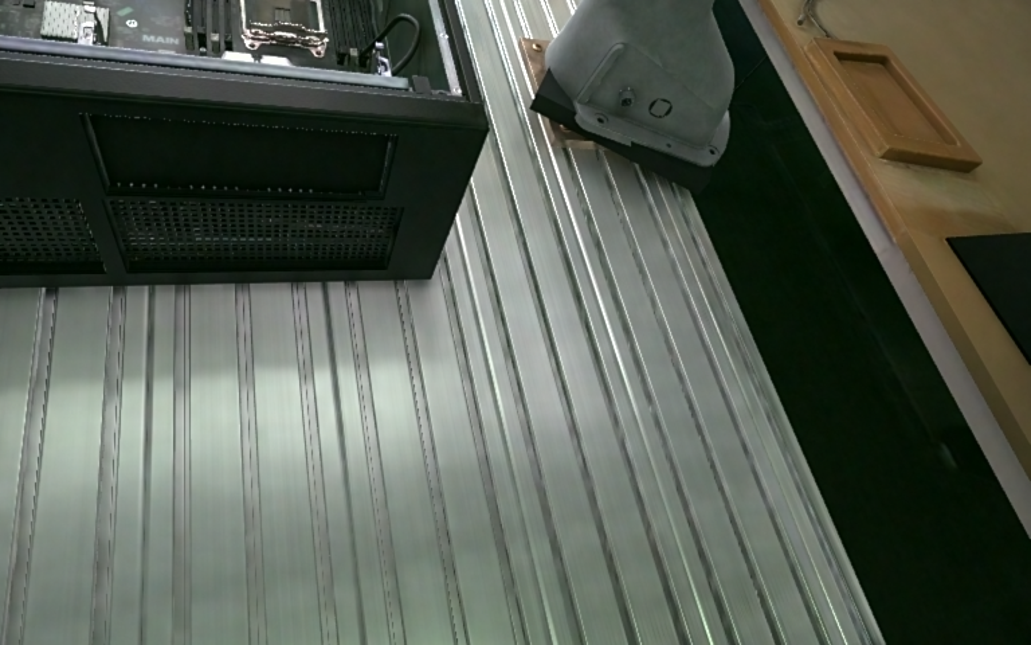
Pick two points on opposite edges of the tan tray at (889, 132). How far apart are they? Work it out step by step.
True span: about 29.2 cm
Edge pixels: (829, 37), (937, 167)
Span in pixels = sqrt((937 - 829)^2 + (167 - 37)^2) = 169 px
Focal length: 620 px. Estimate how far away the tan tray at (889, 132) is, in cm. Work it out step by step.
Depth = focal length * true span / span in pixels = 620 * 29.2 / 169 = 107.1 cm
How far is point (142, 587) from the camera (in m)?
0.362
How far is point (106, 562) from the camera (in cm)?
37.1
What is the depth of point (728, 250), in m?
1.934
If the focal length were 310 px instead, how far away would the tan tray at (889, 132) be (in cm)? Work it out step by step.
Depth = focal length * true span / span in pixels = 310 * 29.2 / 169 = 53.6 cm
